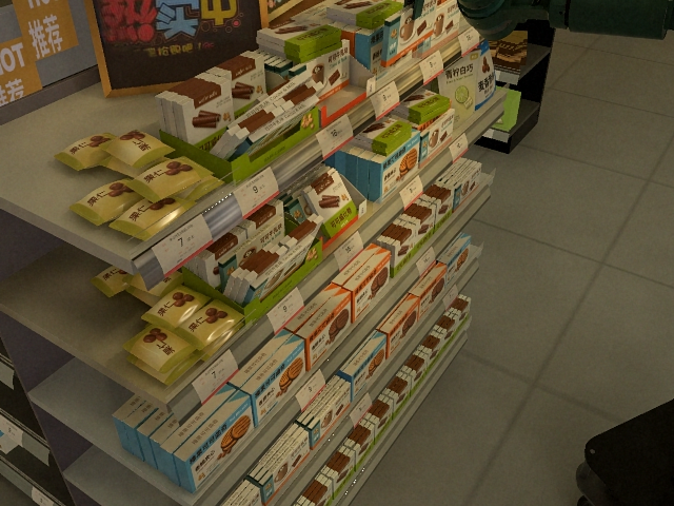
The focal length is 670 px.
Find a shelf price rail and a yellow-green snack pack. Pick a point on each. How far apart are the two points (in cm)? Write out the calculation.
Shelf price rail: pixel (149, 265), depth ≈ 82.0 cm
Yellow-green snack pack: pixel (210, 329), depth ≈ 102.0 cm
Offset in the image plane ≈ 10.8 cm
Depth offset = 102.0 - 82.0 = 20.0 cm
Total distance = sqrt(offset in the image plane^2 + depth offset^2) = sqrt(10.8^2 + 20.0^2) = 22.7 cm
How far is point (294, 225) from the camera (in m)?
1.223
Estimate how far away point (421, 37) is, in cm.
118.8
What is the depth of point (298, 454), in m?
1.481
